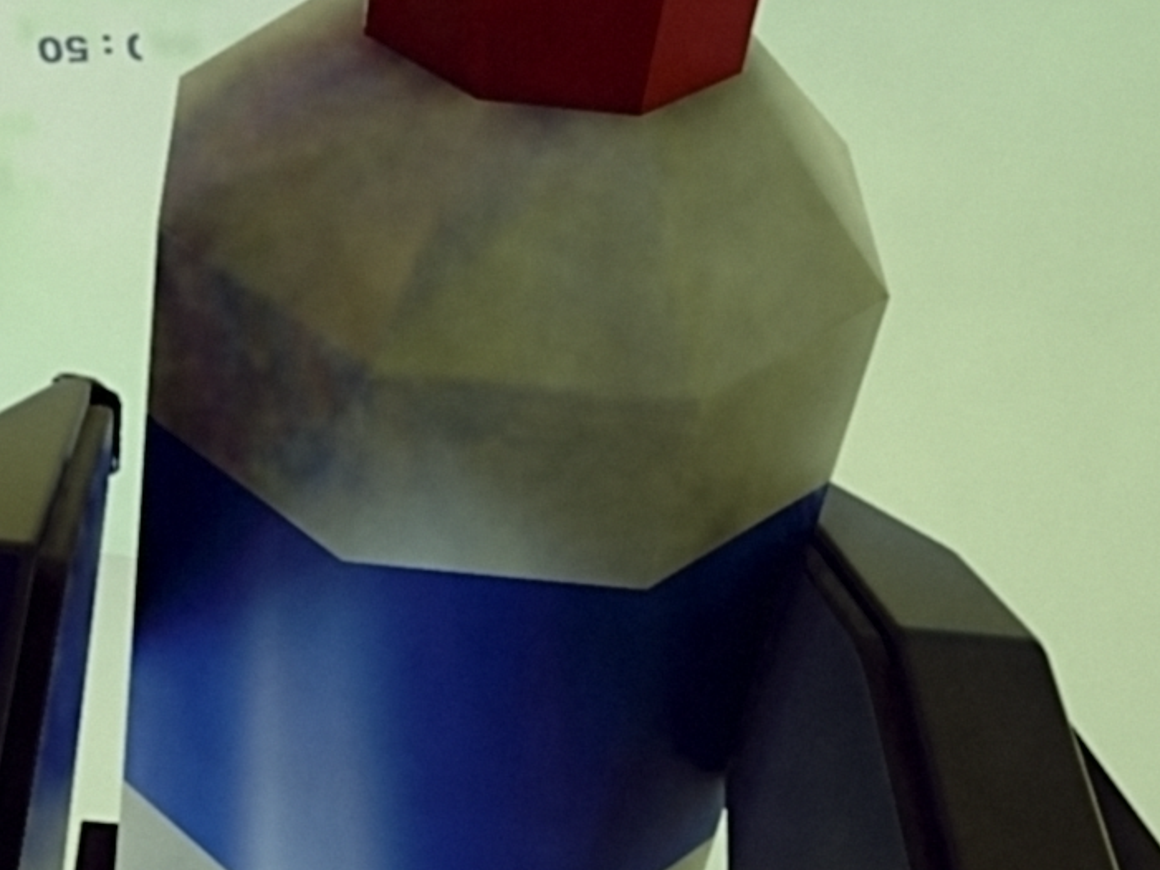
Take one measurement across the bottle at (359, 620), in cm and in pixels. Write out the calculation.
Actual size ≈ 3.0 cm
Endpoints: (134, 591), (754, 671)
Size in pixels = sqrt((754 - 134)^2 + (671 - 591)^2) = 625 px
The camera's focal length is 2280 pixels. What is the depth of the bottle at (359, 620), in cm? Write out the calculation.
Depth = focal length * actual size / size in pixels = 2280 * 3.0 / 625 = 10.9 cm
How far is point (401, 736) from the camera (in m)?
0.106
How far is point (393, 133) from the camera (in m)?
0.094
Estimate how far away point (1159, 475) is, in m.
1.488
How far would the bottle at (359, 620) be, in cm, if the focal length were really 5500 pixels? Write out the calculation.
Depth = focal length * actual size / size in pixels = 5500 * 3.0 / 625 = 26.4 cm
